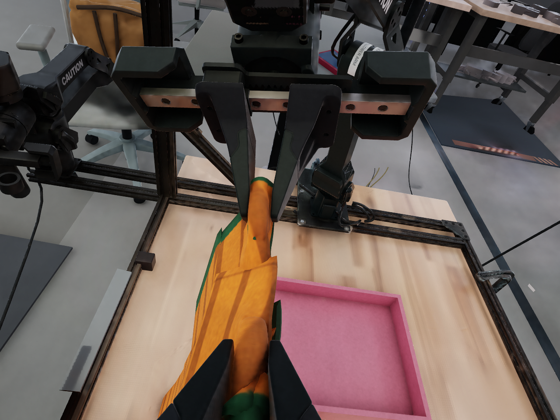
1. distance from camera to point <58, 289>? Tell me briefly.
137.3 centimetres.
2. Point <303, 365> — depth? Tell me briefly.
54.9 centimetres, roughly.
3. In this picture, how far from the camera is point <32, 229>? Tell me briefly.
I'd estimate 155.3 centimetres.
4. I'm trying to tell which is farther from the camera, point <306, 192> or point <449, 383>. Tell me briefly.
Point <306, 192> is the more distant one.
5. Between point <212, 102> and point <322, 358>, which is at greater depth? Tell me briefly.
I'd go with point <322, 358>.
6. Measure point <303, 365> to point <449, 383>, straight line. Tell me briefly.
My estimate is 26.7 centimetres.
